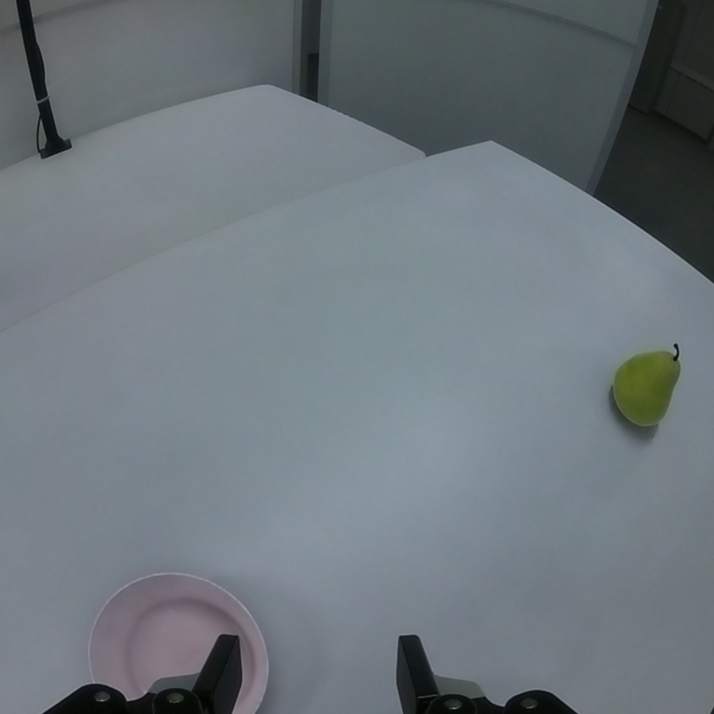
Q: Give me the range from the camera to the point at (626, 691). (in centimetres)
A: The point at (626, 691) lies at roughly 24.2 cm from the camera.
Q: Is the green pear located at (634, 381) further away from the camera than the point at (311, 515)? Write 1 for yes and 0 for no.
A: 1
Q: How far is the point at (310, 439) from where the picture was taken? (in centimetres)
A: From where the picture was taken, the point at (310, 439) is about 37.7 cm away.
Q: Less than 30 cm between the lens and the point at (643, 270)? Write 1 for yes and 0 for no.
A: 0
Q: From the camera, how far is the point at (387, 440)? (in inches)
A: In camera coordinates, the point at (387, 440) has a depth of 15.1 in.
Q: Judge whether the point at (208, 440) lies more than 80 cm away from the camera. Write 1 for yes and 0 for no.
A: 0
